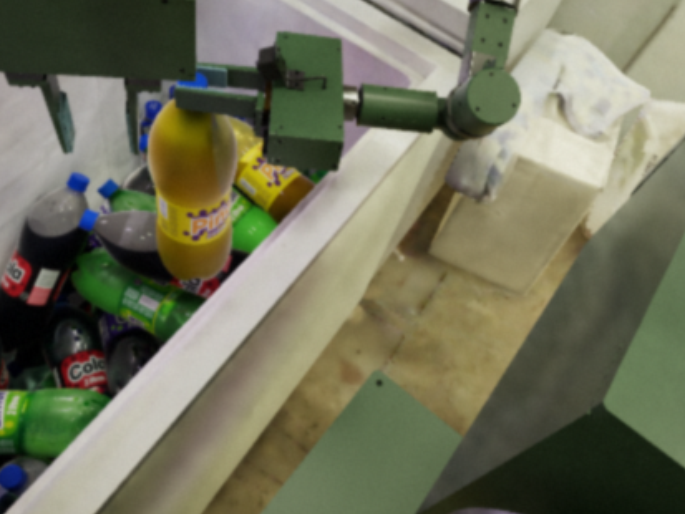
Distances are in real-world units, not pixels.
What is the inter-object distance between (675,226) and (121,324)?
36.81 inches

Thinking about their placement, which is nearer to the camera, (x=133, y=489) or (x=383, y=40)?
(x=133, y=489)

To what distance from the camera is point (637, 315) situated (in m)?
0.225

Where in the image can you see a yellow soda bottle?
[191, 246]

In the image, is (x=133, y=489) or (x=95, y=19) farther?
(x=133, y=489)

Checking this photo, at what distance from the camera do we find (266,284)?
61.5cm

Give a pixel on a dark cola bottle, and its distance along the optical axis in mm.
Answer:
[43, 249], 955 mm

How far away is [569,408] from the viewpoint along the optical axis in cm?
22.2

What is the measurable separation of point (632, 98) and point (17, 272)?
1.292 meters

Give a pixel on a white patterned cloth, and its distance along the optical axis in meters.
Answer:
[581,100], 1.321 meters

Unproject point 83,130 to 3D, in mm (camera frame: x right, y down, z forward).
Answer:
(-415, -204, 978)

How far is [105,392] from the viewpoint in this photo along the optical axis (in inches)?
39.30

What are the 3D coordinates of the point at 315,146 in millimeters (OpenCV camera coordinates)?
(-25, -104, 572)

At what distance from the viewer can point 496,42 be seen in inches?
23.54

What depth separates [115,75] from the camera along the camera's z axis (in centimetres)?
43.0

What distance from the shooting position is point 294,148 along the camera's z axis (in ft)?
1.880

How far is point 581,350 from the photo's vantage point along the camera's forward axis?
0.872ft

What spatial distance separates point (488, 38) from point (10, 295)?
0.828m

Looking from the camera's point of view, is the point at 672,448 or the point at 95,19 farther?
the point at 95,19

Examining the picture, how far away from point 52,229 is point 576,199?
100.1 cm
